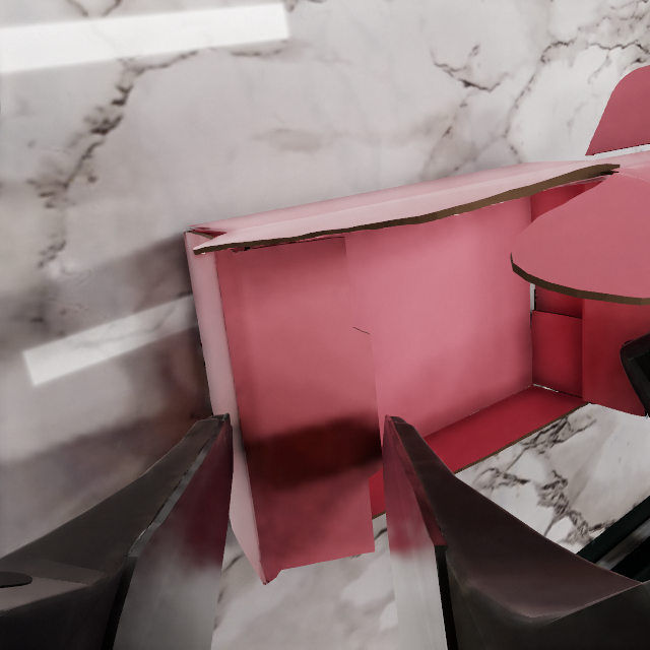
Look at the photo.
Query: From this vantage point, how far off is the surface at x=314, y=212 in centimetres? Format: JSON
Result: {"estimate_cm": 15.6}
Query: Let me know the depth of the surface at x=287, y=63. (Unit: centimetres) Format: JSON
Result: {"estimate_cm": 16.8}
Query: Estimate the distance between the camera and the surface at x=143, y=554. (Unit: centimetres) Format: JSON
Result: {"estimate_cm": 8.4}
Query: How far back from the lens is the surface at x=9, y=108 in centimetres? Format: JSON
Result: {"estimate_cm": 13.3}
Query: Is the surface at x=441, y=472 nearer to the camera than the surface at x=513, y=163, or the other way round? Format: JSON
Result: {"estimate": "surface at x=441, y=472"}
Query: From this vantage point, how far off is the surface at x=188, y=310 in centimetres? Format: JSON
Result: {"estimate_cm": 16.3}
